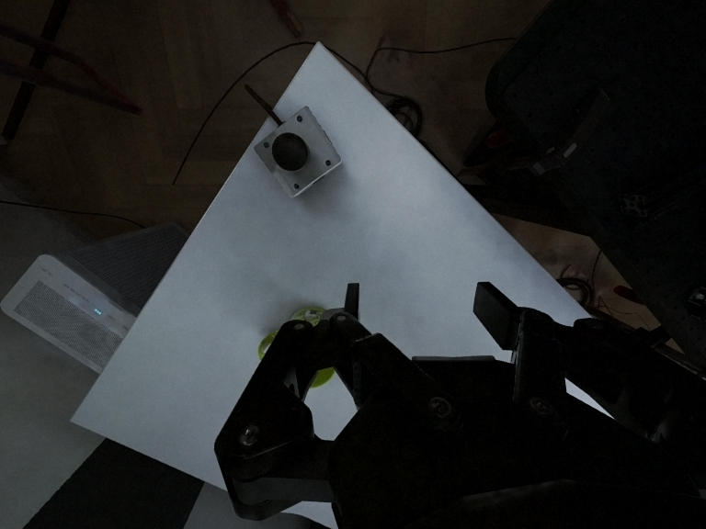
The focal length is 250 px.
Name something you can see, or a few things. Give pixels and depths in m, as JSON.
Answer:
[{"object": "stop button", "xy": [308, 151], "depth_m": 0.267}]

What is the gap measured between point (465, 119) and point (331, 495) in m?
1.205

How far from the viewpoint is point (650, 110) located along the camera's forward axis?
0.979 feet

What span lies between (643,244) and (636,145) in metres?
0.140

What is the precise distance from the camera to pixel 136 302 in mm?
712

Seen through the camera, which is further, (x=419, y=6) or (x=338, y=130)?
(x=419, y=6)

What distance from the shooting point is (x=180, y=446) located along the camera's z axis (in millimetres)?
528

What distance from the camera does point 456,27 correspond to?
0.896 meters

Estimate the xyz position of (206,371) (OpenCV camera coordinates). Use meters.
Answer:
(-0.271, 0.198, 0.469)

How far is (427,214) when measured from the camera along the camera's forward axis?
387 mm

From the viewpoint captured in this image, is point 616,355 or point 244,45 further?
point 244,45

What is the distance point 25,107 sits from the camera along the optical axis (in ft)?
3.067

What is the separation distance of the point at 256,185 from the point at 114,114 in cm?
106.3

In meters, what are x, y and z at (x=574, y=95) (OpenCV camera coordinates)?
(0.253, -0.194, 0.290)

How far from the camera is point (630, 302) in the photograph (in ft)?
4.202

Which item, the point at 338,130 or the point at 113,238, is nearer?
the point at 338,130

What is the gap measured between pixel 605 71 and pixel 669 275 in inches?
12.15

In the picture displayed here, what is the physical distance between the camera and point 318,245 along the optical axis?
1.305ft
